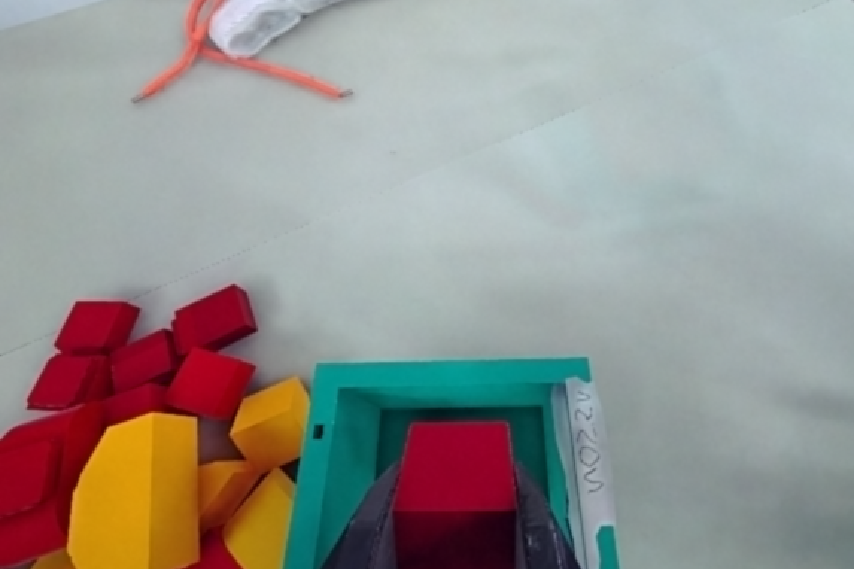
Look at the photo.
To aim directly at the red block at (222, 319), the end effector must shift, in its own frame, down.
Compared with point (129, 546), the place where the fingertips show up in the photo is higher.
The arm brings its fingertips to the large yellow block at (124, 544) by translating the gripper 0.135 m to the left, 0.063 m down and 0.019 m forward.
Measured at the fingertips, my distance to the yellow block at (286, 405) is 0.136 m.
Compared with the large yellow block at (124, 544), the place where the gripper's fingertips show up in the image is higher.
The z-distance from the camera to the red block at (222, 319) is 0.251 m.
